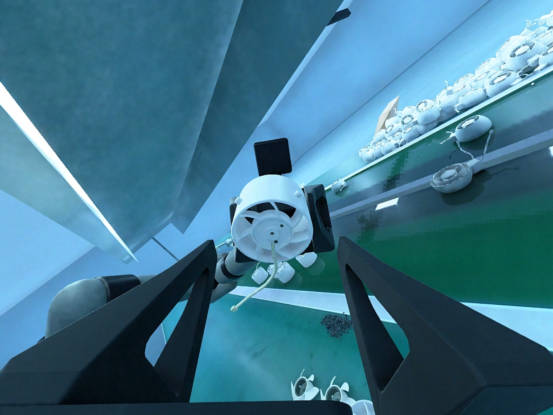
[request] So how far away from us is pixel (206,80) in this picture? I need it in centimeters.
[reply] roughly 103.7 centimeters
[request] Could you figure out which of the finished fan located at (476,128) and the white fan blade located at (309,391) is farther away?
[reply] the finished fan
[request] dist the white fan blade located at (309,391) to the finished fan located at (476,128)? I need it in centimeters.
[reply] roughly 64.5 centimeters
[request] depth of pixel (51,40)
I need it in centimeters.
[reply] roughly 45.7 centimeters
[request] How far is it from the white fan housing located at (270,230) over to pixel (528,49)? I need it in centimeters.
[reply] roughly 89.0 centimeters
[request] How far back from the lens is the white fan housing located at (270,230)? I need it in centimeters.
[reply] roughly 12.7 centimeters
